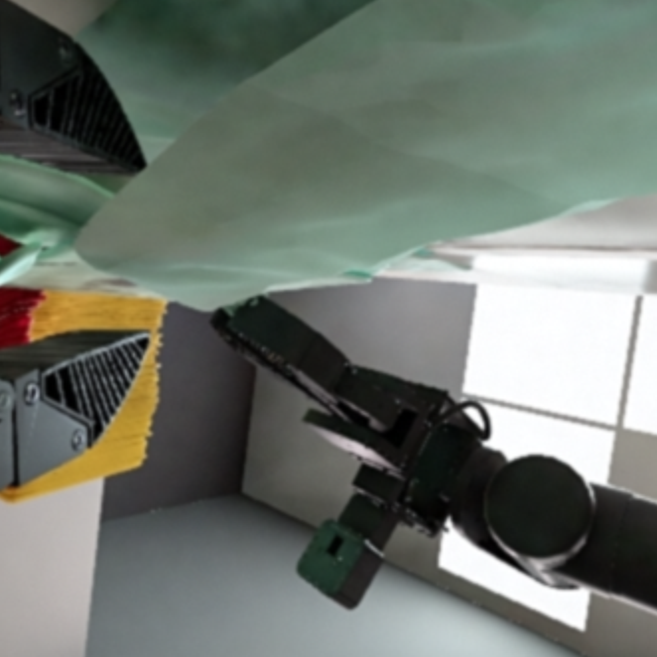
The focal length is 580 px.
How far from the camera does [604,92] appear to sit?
0.084m

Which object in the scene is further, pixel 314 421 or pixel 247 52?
pixel 314 421

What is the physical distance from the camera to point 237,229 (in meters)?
0.164

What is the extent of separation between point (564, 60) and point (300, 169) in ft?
0.199

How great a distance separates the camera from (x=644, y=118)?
0.315ft

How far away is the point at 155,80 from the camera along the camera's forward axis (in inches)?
7.06

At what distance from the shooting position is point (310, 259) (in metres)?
0.215

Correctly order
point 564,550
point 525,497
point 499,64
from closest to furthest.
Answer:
point 499,64
point 564,550
point 525,497

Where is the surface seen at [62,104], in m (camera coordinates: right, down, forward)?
(-0.063, -0.053, 0.135)

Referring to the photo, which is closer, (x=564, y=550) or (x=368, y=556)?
(x=564, y=550)

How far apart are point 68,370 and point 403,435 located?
29.7cm

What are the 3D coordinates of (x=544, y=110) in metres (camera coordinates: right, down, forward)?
(0.034, -0.034, 0.092)

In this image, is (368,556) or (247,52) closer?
(247,52)

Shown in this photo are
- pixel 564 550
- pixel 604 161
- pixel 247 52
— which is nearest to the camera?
pixel 604 161

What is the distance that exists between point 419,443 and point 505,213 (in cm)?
29.5

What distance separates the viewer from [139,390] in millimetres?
1304

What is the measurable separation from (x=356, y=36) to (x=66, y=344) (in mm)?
124

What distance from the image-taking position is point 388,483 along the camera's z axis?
17.07 inches

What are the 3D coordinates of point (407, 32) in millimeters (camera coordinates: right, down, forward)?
(10, -38, 74)

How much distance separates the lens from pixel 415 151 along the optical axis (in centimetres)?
11.6

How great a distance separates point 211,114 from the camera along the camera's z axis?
0.104m

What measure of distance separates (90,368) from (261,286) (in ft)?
0.417
